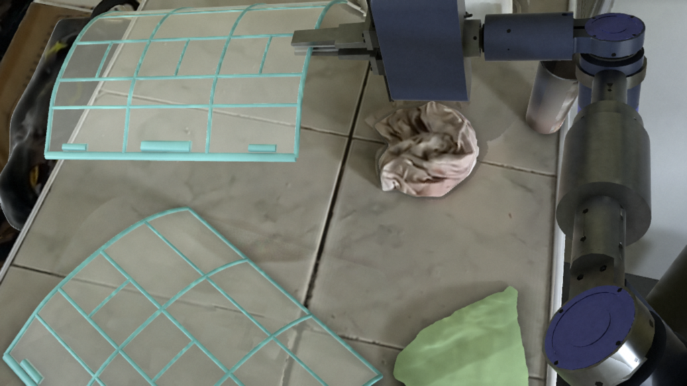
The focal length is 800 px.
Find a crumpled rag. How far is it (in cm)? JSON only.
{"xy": [437, 133], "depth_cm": 95.6}
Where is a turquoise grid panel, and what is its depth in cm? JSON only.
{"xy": [199, 56], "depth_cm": 87.2}
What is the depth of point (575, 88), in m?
0.927
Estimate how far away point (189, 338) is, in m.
0.788
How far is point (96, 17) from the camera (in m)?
0.975
